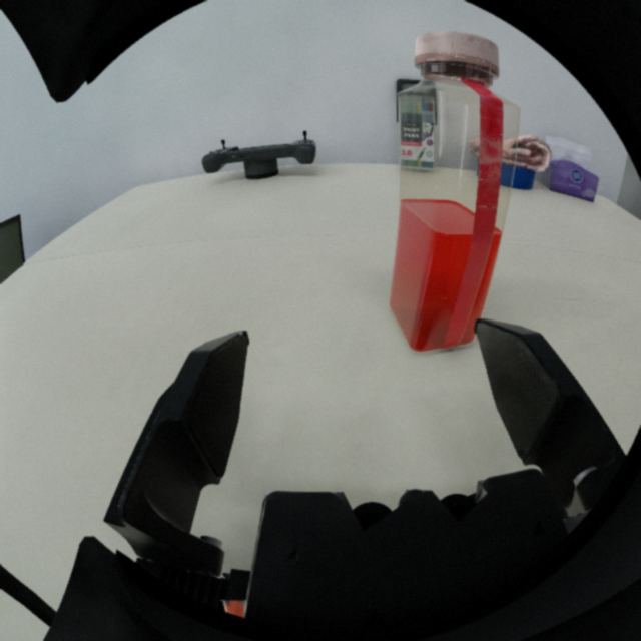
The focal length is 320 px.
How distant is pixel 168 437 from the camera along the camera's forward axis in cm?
6.4

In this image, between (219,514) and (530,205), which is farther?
(530,205)

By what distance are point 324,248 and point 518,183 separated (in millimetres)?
445

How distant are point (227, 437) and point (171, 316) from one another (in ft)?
0.526

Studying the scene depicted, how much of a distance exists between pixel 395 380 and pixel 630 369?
0.582ft

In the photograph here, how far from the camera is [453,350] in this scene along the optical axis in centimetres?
17.7

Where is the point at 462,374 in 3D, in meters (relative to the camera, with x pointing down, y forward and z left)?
(0.030, 0.162, -0.078)

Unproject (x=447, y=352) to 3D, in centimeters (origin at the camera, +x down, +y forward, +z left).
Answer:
(1.8, 17.6, -7.4)

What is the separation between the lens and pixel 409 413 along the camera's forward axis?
0.146 meters

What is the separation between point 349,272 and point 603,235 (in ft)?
1.337

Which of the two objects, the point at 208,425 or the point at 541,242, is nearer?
the point at 208,425

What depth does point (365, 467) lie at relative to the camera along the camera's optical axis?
0.126 meters

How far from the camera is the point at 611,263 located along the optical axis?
0.849ft

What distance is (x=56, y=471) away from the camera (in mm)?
116

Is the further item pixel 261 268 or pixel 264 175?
pixel 264 175

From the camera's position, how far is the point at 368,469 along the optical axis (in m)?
0.125

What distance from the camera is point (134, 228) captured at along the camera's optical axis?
394 mm
